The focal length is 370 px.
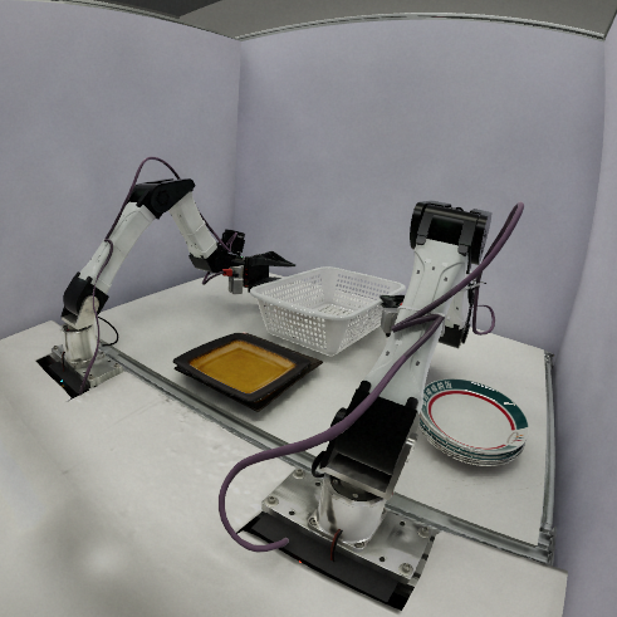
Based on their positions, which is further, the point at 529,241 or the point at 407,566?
the point at 529,241

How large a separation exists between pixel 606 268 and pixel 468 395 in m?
0.40

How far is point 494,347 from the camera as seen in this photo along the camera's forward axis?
2.996ft

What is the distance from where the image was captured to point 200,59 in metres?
1.03

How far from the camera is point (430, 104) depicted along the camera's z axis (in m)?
0.91

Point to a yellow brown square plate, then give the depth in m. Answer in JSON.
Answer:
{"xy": [229, 368], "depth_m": 0.688}

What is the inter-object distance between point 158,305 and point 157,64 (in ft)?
2.46

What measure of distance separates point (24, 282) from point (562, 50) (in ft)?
5.02

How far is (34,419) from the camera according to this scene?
1.634ft

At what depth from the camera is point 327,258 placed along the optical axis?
123.3cm

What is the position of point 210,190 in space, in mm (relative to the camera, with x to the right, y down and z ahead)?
(-342, -423, 1255)

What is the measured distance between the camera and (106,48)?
0.75 meters

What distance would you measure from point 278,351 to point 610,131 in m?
0.95

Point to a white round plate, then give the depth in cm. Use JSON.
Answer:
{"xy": [488, 416], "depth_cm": 58.1}

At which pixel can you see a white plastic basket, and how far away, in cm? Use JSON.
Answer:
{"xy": [336, 336], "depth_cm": 75.3}

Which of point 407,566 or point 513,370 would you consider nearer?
point 407,566

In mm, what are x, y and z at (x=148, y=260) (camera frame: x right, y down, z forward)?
(-507, -158, 1116)

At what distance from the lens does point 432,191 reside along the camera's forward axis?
0.99 metres

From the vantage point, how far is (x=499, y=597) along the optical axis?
29.2 cm

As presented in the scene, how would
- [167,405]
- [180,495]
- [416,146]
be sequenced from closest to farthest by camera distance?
[180,495], [167,405], [416,146]
